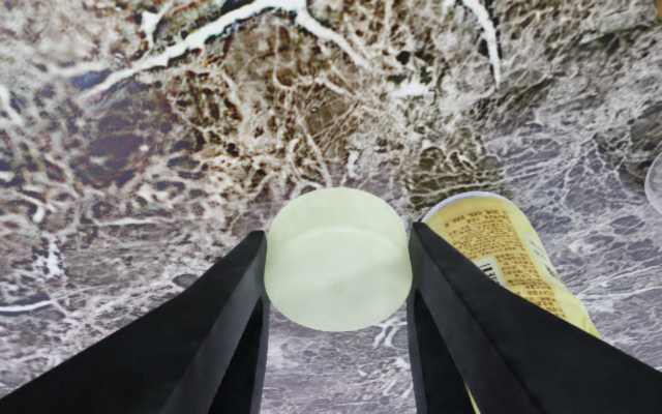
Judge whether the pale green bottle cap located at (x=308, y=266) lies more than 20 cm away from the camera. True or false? false
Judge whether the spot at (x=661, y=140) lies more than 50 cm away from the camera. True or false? false
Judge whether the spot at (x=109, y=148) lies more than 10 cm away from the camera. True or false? true
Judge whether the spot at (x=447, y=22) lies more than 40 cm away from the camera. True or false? false
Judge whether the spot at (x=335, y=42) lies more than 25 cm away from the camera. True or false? false
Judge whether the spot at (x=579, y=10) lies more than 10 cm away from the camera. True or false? true
